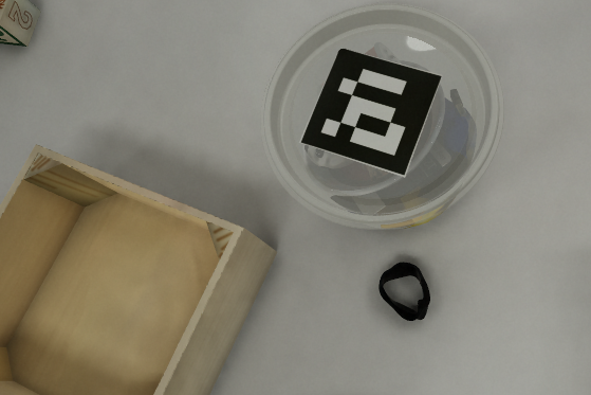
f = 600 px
Q1. Planning a pinch grasp on the clear round lid: how wide is it?
A1. 12 cm

Q2. Which is closer to the camera if you compare the wooden box seen at (x=146, y=323) and the clear round lid?
A2. The clear round lid

